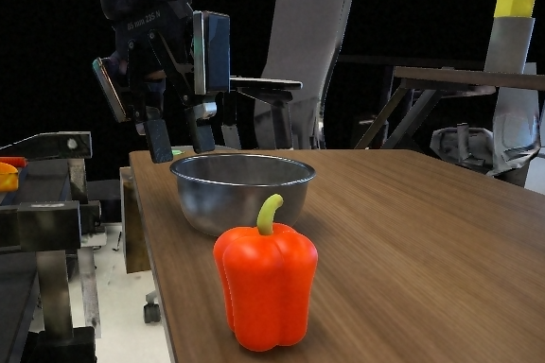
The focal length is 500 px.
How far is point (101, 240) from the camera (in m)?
0.563
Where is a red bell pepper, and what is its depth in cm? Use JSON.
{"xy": [262, 302], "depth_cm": 22.7}
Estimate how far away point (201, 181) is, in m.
0.363
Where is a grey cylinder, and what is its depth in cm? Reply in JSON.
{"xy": [508, 46], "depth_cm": 58.5}
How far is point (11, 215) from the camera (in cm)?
28.7
